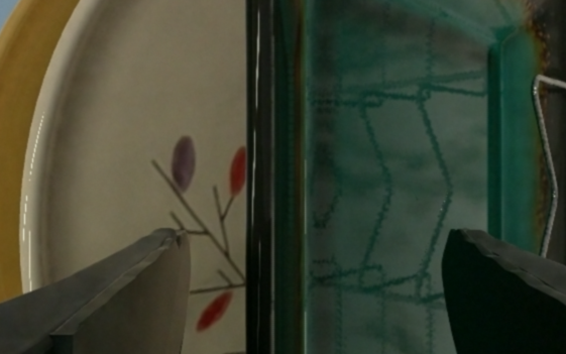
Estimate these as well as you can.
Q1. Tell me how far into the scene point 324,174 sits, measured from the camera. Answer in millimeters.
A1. 137

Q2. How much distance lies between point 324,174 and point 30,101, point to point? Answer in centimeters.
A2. 8.1

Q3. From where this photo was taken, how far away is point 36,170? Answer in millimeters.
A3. 137

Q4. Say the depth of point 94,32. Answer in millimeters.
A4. 149

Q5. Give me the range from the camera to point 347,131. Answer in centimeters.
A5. 14.4

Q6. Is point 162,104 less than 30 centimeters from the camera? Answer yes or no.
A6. yes

